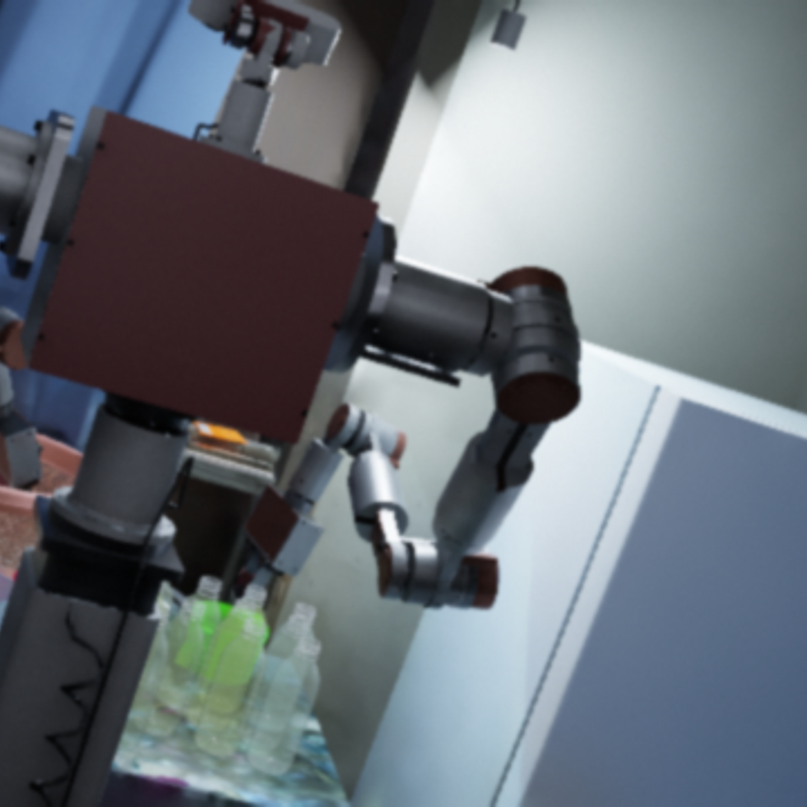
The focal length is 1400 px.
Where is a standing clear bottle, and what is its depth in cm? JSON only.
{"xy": [279, 718], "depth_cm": 180.2}
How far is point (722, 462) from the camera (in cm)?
168.9
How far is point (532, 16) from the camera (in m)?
2.251
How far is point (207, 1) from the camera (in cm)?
142.0
